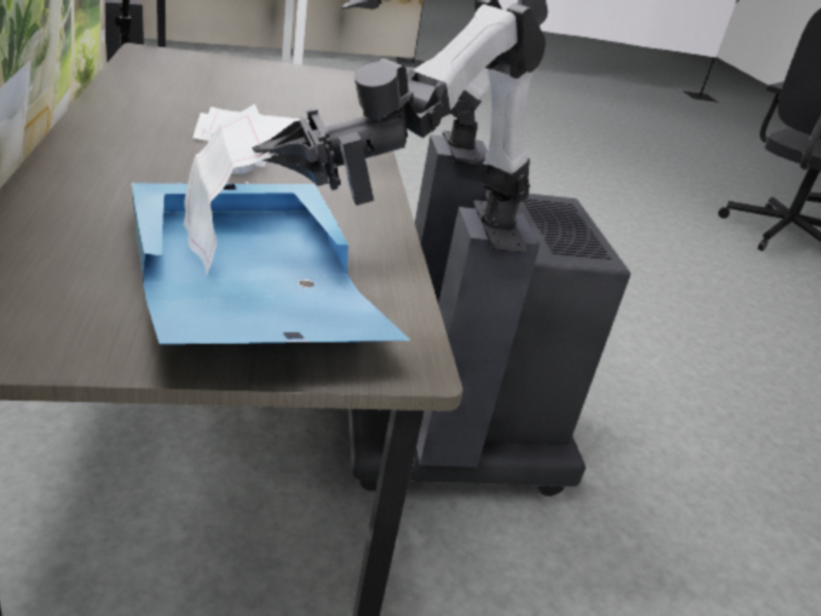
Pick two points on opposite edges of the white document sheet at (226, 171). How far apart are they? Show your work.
Physical span ≈ 22.2 cm
Opposite edges: (188, 236), (260, 117)
Span in pixels = √((260 − 188)² + (236 − 117)²) = 139 px
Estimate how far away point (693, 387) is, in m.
2.44
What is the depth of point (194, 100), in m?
1.80
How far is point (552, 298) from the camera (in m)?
1.60
